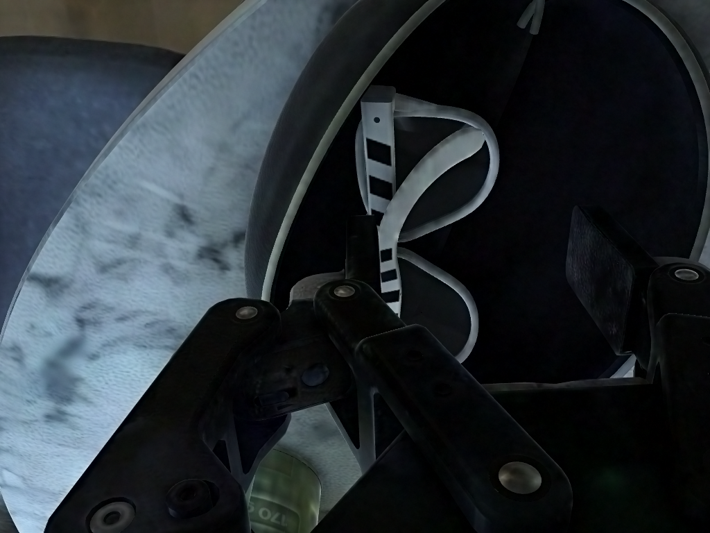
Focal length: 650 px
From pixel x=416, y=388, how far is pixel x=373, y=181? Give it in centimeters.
11.2
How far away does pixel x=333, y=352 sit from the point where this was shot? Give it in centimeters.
12.3
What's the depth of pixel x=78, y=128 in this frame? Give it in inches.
22.1
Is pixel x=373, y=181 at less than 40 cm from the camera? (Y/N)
Y.
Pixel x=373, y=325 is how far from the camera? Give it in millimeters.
113
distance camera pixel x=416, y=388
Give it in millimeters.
90
